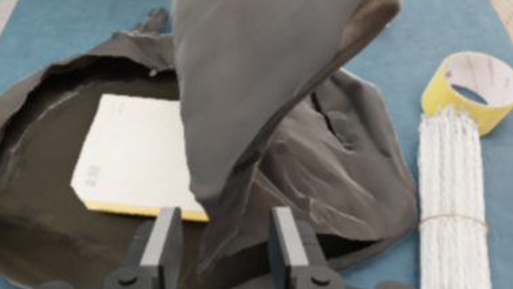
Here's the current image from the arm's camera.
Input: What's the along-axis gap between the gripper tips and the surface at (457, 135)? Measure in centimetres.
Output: Something like 23.9 cm.
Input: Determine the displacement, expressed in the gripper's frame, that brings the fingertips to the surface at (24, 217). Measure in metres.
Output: Shift 0.181 m left, 0.095 m down and 0.178 m forward.
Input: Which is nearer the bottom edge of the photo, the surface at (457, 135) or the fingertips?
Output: The fingertips are closer to the bottom edge than the surface at (457, 135).
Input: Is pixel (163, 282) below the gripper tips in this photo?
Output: Yes.
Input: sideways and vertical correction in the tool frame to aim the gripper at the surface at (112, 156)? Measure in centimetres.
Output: It's 12.0 cm left and 6.6 cm down.
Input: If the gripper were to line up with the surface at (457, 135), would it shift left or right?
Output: Right for the surface at (457, 135).
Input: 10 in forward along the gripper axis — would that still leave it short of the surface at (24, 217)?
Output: No.
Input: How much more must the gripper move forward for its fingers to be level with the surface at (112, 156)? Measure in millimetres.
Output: Still 251 mm.
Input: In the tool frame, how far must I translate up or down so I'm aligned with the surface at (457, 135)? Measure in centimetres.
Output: It's 3.9 cm down in the gripper's frame.
